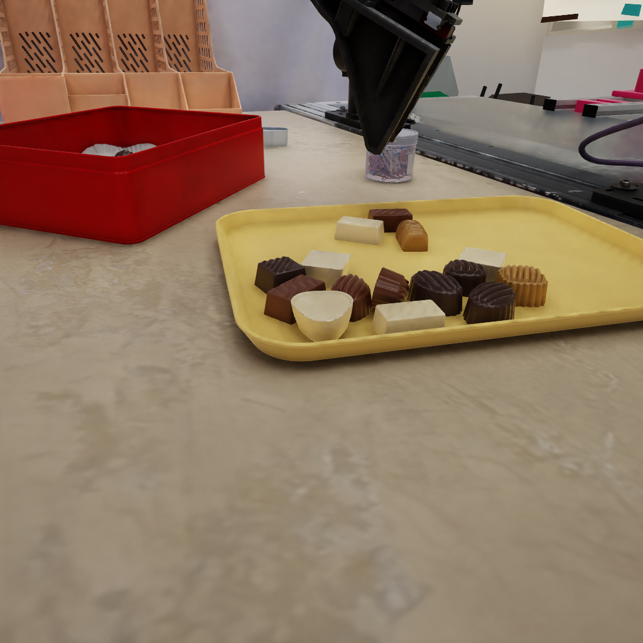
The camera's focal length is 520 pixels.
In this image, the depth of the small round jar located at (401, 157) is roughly 57.3 centimetres.
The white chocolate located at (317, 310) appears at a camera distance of 27.4 centimetres.
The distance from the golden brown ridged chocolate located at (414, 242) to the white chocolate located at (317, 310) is 14.3 centimetres.
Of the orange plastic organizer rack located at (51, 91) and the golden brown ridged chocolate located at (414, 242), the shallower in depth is the golden brown ridged chocolate.
